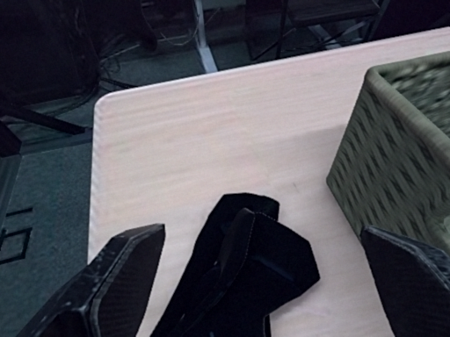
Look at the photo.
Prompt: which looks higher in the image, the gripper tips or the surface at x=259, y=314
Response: In the image, the gripper tips appear higher than the surface at x=259, y=314.

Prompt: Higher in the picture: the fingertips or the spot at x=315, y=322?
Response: The fingertips are higher in the picture.

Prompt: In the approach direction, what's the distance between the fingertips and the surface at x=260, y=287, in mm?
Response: The axial distance from the jaws to the surface at x=260, y=287 is 53mm.

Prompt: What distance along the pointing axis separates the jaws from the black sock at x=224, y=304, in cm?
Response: Moving straight along its axis, the tool tip reaches the level of the black sock at x=224, y=304 after 4.2cm.

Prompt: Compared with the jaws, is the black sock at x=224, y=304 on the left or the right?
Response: Measured against the claw, the black sock at x=224, y=304 lies left.

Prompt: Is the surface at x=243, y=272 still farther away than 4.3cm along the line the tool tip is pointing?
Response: yep

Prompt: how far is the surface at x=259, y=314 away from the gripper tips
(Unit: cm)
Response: Measured from the fingertips, the surface at x=259, y=314 is 10.3cm away.

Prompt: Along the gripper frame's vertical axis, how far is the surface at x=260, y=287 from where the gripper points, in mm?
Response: In the gripper's own frame, the vertical correction needed to align with the surface at x=260, y=287 is 80mm down.

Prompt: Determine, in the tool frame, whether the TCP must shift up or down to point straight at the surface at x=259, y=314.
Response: In the gripper's own frame, the vertical direction toward the surface at x=259, y=314 is down.

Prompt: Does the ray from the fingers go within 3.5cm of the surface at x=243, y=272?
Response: nope

